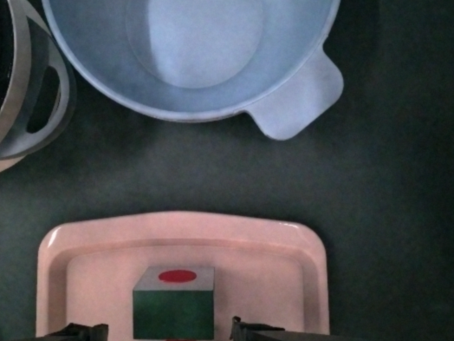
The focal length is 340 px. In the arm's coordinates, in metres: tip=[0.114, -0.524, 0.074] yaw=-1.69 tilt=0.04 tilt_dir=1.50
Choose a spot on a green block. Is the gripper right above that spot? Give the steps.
Green block: at (171, 292)
Going straight down, the gripper lands at: (172, 319)
Error right in the picture ~ 0.000 m
Error up in the picture ~ 0.011 m
Picture right, in the arm's axes = (cos(yaw), sin(yaw)) = (cos(-1.69), sin(-1.69)) = (-0.119, -0.993)
Picture up, in the arm's axes = (-sin(yaw), cos(yaw)) = (0.993, -0.119)
Move = error right * picture right + error up * picture up = 0.000 * (-0.119, -0.993) + 0.011 * (0.993, -0.119) = (0.011, -0.001) m
Target = tip + move = (0.114, -0.524) + (0.011, -0.001) = (0.125, -0.525) m
Distance to move = sqrt(0.011**2 + (-0.001)**2) = 0.011 m
Lined up (within 0.02 m)? 0.011 < 0.02, so yes
